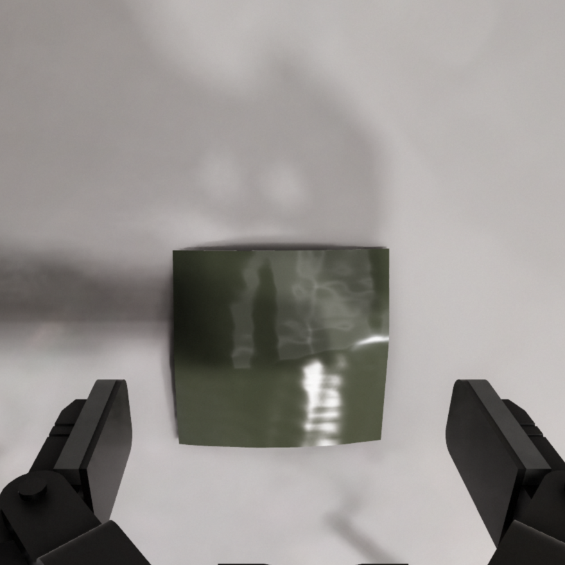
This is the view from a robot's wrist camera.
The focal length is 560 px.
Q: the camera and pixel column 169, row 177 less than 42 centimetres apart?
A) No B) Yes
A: B)
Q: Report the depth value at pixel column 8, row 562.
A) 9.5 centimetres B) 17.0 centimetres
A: A)
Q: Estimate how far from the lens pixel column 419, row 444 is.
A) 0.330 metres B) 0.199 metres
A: B)
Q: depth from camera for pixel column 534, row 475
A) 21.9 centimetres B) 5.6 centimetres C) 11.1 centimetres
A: C)
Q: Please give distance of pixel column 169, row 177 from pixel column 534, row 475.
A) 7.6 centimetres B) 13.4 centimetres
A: B)
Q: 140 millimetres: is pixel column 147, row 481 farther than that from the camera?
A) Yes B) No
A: A)
